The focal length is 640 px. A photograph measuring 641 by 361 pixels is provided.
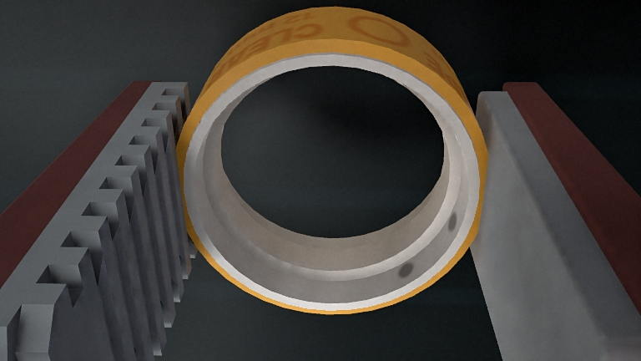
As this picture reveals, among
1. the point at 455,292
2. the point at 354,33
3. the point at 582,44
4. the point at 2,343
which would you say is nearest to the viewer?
the point at 2,343

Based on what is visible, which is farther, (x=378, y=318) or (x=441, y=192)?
(x=378, y=318)

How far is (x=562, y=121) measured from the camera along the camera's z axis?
0.06 metres

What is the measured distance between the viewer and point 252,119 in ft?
0.34

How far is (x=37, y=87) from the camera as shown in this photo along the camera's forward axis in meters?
0.10

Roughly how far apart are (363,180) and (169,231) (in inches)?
1.92

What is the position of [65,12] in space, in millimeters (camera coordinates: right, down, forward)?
(-38, -25, 96)

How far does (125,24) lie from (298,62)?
0.05m

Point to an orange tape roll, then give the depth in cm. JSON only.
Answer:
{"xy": [337, 33], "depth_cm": 6.3}

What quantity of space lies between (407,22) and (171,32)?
3.5 centimetres

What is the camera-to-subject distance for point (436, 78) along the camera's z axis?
6.3 centimetres

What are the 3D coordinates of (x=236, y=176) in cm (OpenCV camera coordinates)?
(-1.4, -0.1, 10.9)

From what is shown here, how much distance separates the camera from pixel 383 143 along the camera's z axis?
4.11 inches

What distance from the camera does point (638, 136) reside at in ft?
0.34

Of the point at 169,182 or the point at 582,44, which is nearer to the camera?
the point at 169,182

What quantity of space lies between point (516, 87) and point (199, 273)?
71 millimetres

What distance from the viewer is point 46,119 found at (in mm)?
105

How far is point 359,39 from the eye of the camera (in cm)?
6.2
